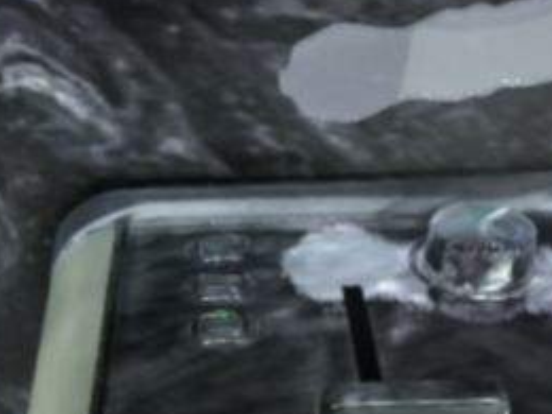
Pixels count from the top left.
**Camera-to-point at (128,251) range in cm? Digits only.**
26.9

**What's the depth of the point at (336,270) in this frame in cm? Digits only.**
26.0

**the depth at the point at (538,177) in cm? Digits only.**
29.6

**Is the distance from the camera to the point at (480,102) smaller than the distance from the camera to the point at (281,353)?**
no

